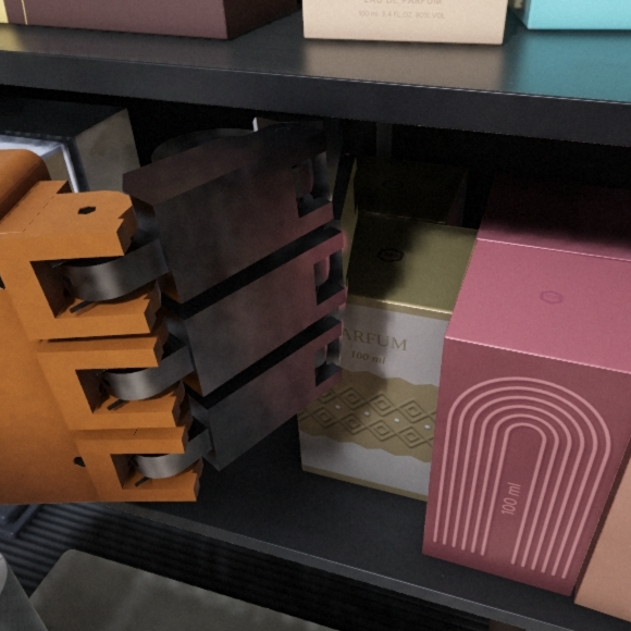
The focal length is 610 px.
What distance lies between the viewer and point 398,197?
0.40 metres

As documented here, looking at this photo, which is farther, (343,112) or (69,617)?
(69,617)

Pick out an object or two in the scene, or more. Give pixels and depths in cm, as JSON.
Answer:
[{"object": "rose pink box", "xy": [535, 421], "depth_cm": 26.6}]

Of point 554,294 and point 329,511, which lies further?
point 329,511

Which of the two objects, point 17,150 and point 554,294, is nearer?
point 17,150

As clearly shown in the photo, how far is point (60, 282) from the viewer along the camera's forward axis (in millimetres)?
169

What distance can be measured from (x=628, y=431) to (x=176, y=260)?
20.0 cm

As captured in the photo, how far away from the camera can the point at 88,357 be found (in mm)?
173

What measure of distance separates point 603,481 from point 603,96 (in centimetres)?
18.0

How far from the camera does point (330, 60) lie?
0.21 m

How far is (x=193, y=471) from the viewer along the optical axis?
213 mm

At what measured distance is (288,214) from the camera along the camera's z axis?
0.635ft

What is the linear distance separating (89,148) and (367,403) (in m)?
0.22

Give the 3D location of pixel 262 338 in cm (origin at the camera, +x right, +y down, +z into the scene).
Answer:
(-1.8, 0.8, 20.8)

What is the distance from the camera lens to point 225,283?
19.4 cm

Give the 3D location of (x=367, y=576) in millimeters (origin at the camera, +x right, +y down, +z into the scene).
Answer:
(30, 151, 351)

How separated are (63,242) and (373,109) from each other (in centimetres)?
10.0

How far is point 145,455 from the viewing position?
0.660 feet
